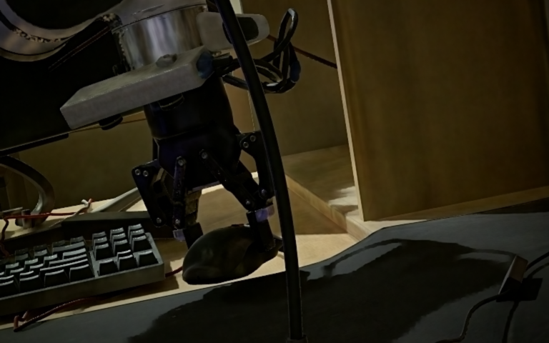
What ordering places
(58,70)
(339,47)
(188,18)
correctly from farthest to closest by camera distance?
(58,70), (339,47), (188,18)

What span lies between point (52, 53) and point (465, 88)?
41.0 cm

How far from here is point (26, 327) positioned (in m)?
1.002

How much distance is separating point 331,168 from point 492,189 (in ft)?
1.305

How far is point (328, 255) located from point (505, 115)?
0.769ft

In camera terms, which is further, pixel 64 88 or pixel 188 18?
pixel 64 88

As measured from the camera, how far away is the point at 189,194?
1.014 meters

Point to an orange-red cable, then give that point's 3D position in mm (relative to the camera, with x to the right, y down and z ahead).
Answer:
(21, 319), at (-227, 132, 1013)

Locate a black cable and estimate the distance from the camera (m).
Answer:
(515, 280), 0.767 m

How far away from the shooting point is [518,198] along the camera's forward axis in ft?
3.705

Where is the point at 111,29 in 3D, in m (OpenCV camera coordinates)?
(-0.142, -0.124, 0.987)

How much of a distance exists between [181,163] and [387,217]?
24.7 cm

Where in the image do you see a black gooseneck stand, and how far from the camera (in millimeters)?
(274, 150), 544 millimeters

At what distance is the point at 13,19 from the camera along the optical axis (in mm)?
931

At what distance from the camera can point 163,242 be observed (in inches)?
51.28

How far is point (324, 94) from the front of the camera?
5.664 ft

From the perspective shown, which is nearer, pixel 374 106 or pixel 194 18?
pixel 194 18

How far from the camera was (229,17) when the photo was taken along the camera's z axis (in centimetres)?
53.1

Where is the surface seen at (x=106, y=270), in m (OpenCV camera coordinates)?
(-0.159, 0.094, 1.071)

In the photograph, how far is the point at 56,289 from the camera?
1056 mm
